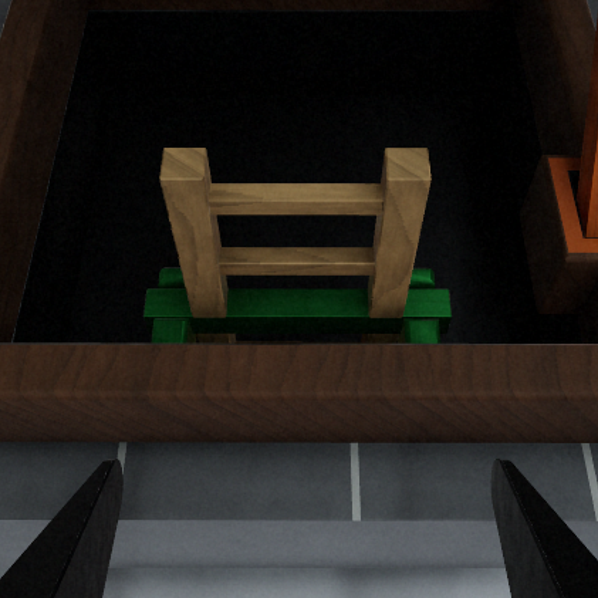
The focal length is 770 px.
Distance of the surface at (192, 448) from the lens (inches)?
6.3 inches
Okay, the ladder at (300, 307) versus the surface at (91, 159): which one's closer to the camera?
the ladder at (300, 307)
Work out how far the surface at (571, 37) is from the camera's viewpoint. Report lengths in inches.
7.7 inches
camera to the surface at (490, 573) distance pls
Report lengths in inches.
7.3 inches
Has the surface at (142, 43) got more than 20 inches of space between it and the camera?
no
